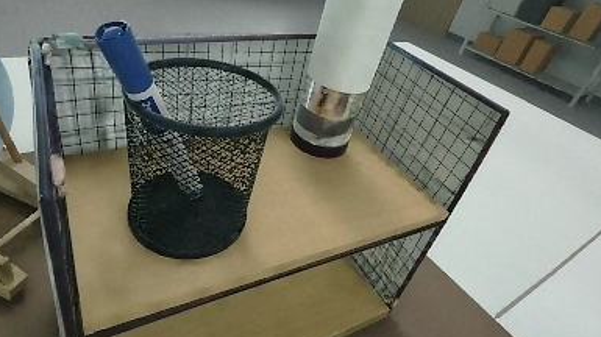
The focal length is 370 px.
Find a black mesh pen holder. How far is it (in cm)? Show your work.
Location: (214, 228)
Edge pixels: (202, 58), (202, 258)
Apparent size = 258 - 58 = 200 px
Physical size ≈ 13.0 cm
Depth = focal length × physical size / apparent size = 370 × 13.0 / 200 = 24.1 cm
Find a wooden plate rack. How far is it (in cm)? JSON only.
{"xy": [5, 278], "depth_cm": 32.7}
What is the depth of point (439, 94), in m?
0.323
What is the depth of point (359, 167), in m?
0.352
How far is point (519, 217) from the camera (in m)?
0.602
